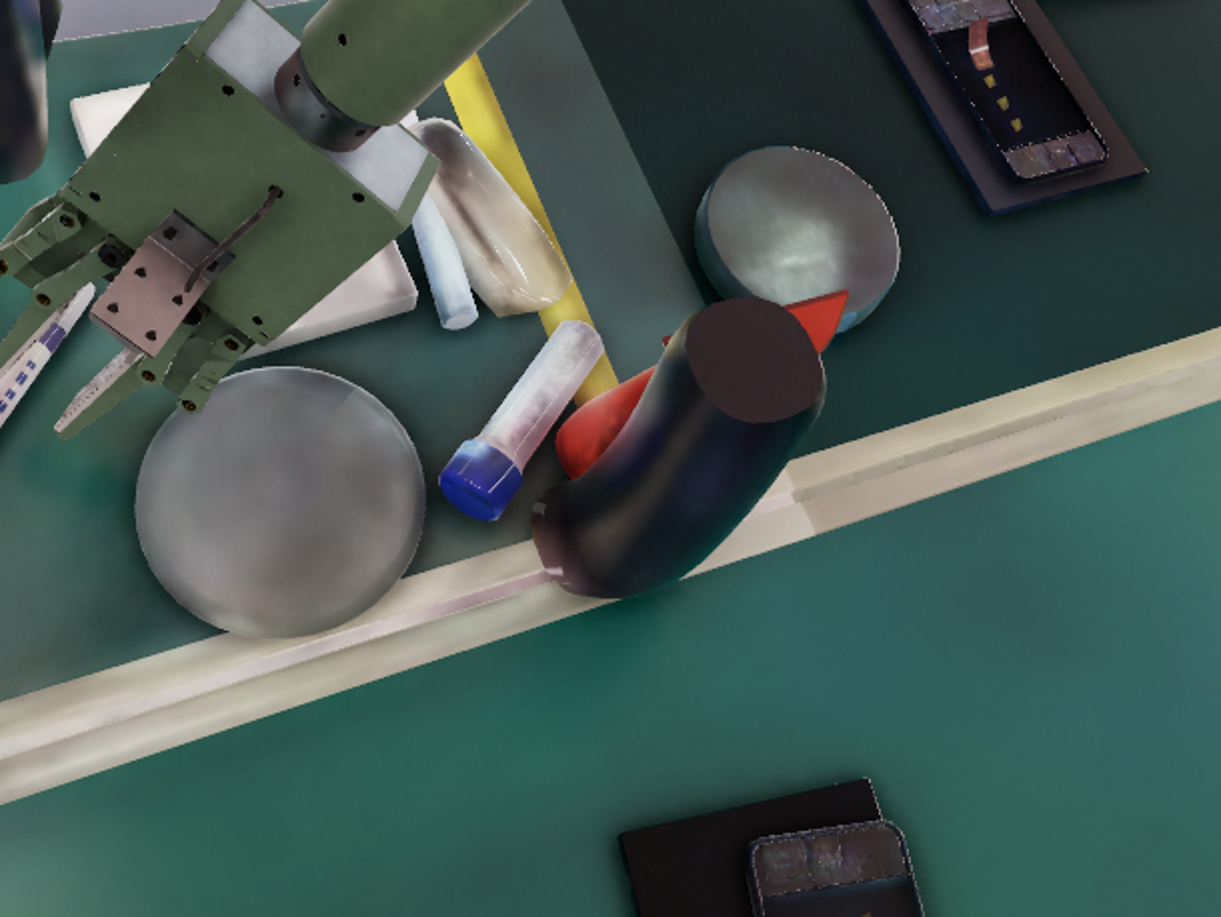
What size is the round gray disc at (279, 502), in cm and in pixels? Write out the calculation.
Real span ≈ 12.9 cm
Opposite edges: (136, 502), (425, 502)
Span in pixels = 425 - 136 = 289 px
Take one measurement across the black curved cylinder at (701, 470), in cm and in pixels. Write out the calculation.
Real span ≈ 6.2 cm
Opposite edges: (632, 414), (750, 511)
Span in pixels = √((750 - 632)² + (511 - 414)²) = 153 px
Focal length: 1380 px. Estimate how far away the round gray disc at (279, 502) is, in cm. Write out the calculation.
Distance = focal length · real span / span in pixels = 1380 · 12.9 / 289 = 61.6 cm
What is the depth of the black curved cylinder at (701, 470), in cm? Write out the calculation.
Distance = focal length · real span / span in pixels = 1380 · 6.2 / 153 = 55.9 cm
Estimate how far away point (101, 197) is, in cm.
48.6
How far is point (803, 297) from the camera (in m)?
0.738
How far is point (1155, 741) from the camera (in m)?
0.679
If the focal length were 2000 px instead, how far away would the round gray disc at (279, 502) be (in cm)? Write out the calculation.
Distance = focal length · real span / span in pixels = 2000 · 12.9 / 289 = 89.3 cm
